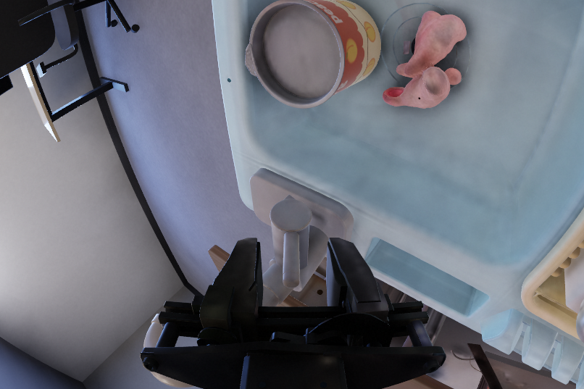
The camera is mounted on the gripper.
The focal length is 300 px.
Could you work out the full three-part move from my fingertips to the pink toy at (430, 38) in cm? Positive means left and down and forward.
[-7.3, -11.0, 3.7]
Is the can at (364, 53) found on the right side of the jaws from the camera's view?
yep
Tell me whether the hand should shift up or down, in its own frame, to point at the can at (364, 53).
up
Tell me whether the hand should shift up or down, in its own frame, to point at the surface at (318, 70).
up
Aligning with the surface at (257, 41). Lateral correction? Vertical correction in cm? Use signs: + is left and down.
[2.3, -10.7]
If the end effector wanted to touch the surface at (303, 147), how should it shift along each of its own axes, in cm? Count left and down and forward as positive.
[-0.8, -3.0, 10.8]
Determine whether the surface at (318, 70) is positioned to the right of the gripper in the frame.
yep
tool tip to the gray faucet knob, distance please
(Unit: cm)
3.1
